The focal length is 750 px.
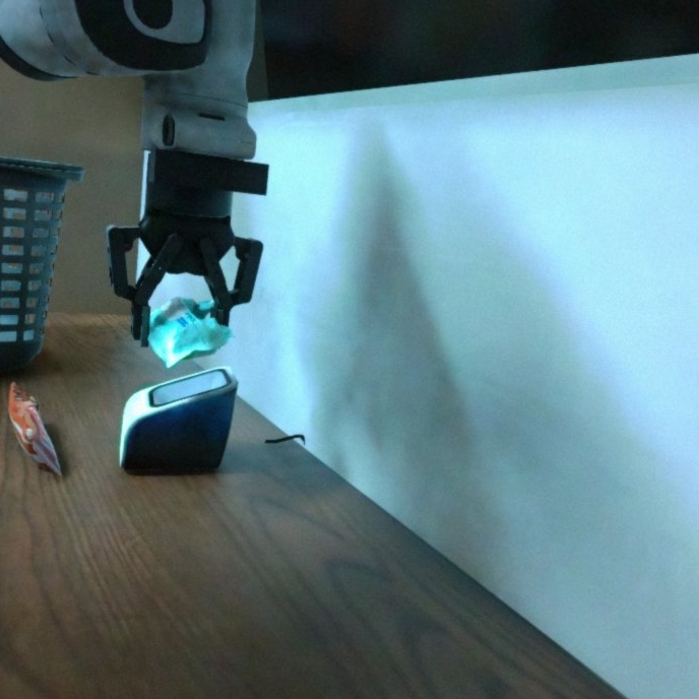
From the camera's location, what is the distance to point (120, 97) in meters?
1.415

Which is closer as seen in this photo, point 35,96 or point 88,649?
point 88,649

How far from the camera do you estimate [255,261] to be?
0.689 m

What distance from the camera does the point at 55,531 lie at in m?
0.588

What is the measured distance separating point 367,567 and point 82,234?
107.6cm

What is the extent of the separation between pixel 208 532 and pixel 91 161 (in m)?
1.019

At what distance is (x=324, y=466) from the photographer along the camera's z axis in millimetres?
793

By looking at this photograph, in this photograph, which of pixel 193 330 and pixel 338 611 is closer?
pixel 338 611

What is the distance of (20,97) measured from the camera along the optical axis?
135.0cm

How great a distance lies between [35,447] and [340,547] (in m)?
0.289

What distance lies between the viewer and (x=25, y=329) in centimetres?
98.7

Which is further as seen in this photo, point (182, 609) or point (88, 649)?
point (182, 609)

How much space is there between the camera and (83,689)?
41.4 centimetres

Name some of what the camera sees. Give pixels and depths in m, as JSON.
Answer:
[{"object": "barcode scanner", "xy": [193, 438], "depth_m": 0.723}, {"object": "chocolate wafer bar", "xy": [23, 407], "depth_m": 0.759}, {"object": "grey plastic basket", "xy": [12, 345], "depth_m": 0.981}]

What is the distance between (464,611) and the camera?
0.537 metres

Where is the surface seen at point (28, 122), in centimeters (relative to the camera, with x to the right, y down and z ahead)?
(-57.8, -41.0, 136.4)

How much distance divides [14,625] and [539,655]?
33.7cm

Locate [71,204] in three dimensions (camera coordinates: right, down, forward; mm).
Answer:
(-524, -273, 1421)
